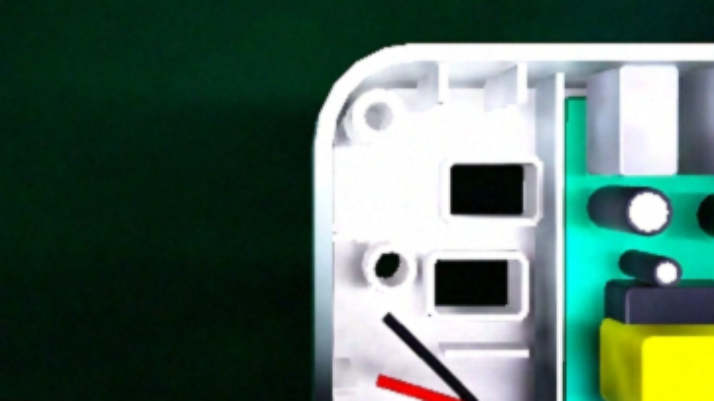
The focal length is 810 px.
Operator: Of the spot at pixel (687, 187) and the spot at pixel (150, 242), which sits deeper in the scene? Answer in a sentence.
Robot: When the spot at pixel (687, 187) and the spot at pixel (150, 242) are compared by camera distance, the farther is the spot at pixel (150, 242).
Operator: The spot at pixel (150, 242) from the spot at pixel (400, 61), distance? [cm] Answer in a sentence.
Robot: The estimated distance from the spot at pixel (400, 61) to the spot at pixel (150, 242) is 10.7 cm.
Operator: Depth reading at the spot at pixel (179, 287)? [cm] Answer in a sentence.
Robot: The range from the camera to the spot at pixel (179, 287) is 18.0 cm.
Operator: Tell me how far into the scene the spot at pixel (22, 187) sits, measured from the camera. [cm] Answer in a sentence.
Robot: The camera sees the spot at pixel (22, 187) at a depth of 17.8 cm.
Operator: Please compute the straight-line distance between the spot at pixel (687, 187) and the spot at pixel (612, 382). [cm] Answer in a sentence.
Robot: The distance separating the spot at pixel (687, 187) and the spot at pixel (612, 382) is roughly 2.6 cm.
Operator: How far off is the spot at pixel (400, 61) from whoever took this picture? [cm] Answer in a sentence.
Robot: The spot at pixel (400, 61) sits 8.9 cm from the camera.
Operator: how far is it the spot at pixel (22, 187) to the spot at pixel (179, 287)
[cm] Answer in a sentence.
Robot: The vector from the spot at pixel (22, 187) to the spot at pixel (179, 287) has a length of 4.2 cm.
